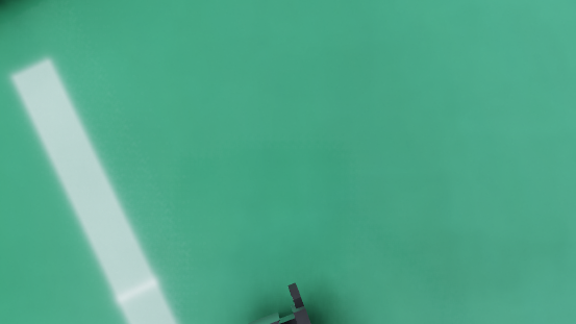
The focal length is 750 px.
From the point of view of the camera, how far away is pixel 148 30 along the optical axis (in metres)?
0.117

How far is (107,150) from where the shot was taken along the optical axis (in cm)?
11.5

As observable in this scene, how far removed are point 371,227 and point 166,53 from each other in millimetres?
42

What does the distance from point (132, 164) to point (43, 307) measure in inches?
1.00

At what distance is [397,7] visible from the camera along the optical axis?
0.390 feet

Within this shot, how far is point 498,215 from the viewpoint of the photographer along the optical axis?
0.384 feet

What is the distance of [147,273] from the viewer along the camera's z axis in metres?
0.114

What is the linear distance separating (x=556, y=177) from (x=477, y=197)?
1.3cm

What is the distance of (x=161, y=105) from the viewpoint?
0.116 metres

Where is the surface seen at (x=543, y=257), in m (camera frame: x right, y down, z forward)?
(0.039, 0.015, 0.117)

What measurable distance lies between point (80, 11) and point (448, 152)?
0.061m

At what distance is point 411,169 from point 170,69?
41 millimetres

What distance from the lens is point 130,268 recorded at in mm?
114

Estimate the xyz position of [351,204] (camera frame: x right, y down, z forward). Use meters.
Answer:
(0.010, 0.007, 0.116)

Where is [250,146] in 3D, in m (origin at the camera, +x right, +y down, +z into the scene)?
(-0.006, -0.002, 0.116)

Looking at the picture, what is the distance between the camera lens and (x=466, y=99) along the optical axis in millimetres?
118

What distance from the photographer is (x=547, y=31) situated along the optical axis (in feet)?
0.392
